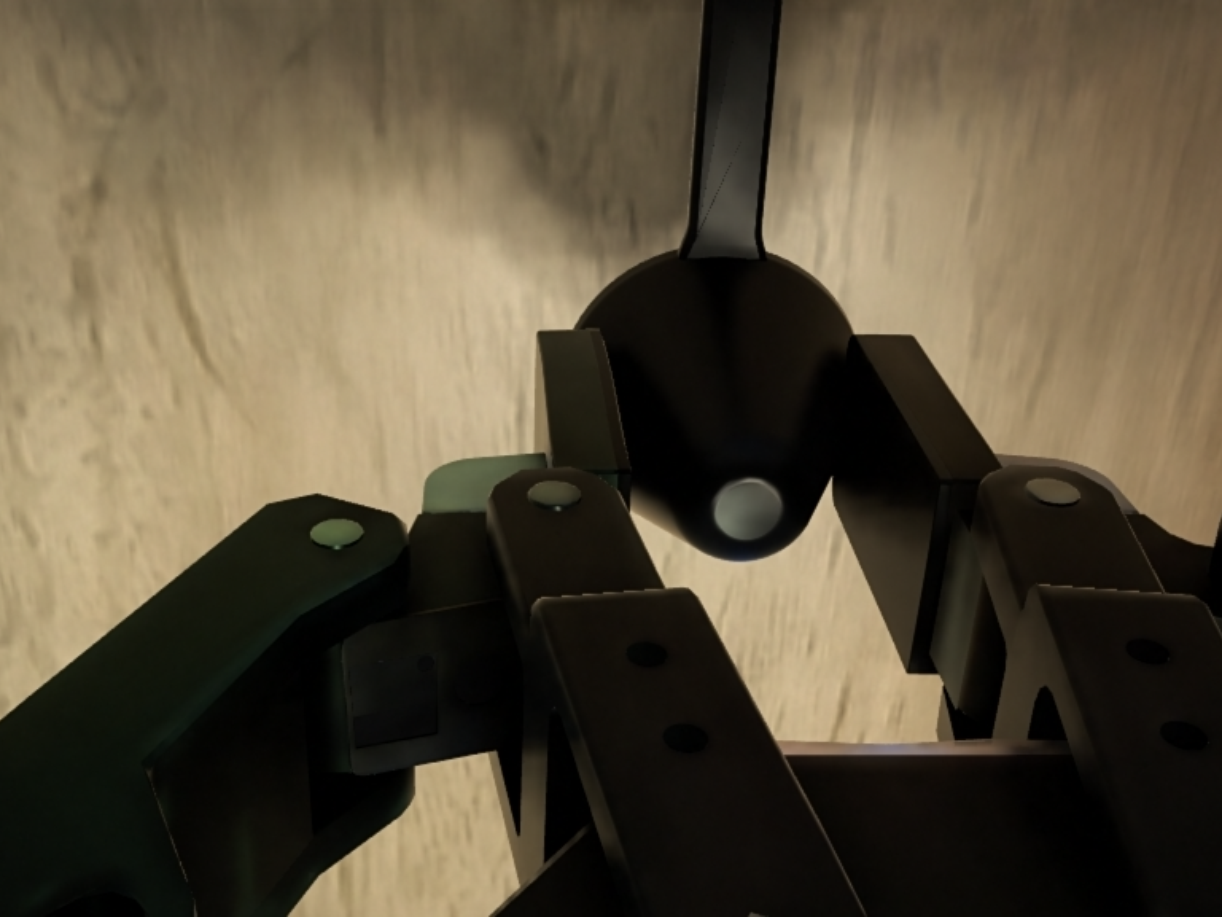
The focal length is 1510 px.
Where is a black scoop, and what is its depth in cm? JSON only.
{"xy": [758, 451], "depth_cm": 15.2}
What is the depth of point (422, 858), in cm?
27.0
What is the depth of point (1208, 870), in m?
0.08
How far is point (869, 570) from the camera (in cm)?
16.0
